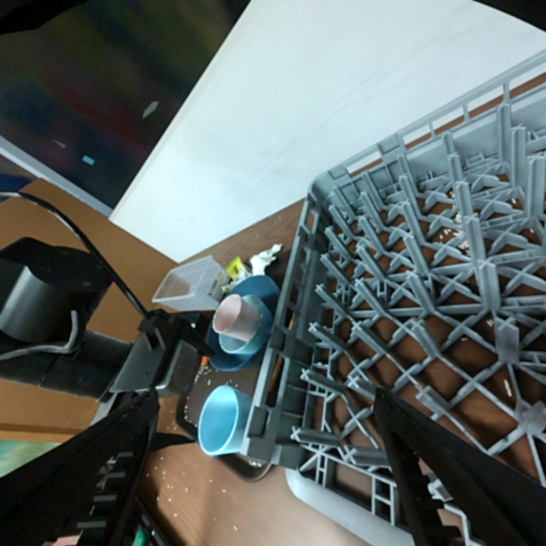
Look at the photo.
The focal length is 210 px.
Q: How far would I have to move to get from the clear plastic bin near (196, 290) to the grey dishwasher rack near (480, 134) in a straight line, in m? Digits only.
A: 0.599
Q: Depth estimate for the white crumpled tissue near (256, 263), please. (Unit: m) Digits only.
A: 0.524
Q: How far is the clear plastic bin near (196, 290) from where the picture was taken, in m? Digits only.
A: 0.544
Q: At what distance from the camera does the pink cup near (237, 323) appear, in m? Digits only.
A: 0.370
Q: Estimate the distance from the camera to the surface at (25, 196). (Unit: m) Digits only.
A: 0.183
